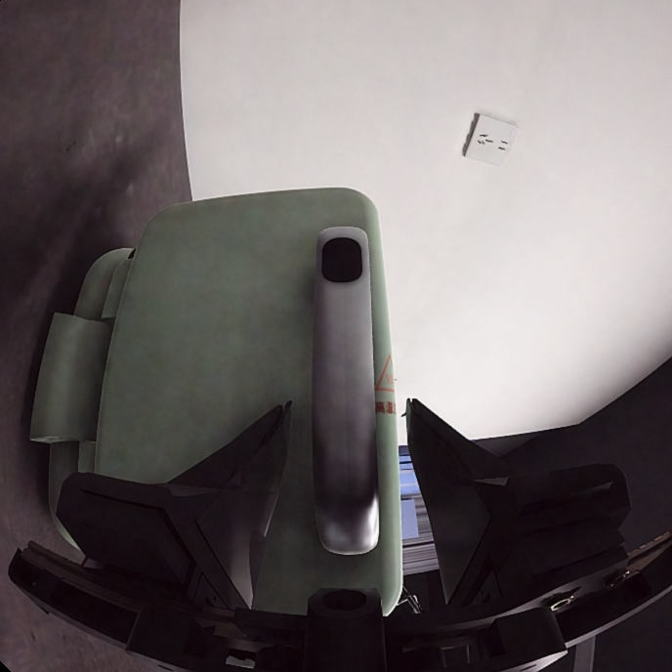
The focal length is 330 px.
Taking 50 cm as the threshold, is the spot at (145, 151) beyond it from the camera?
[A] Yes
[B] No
[B] No
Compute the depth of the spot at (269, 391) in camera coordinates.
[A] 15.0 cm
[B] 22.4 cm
[A] 15.0 cm
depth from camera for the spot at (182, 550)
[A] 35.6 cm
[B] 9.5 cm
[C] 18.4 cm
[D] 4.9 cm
[D] 4.9 cm
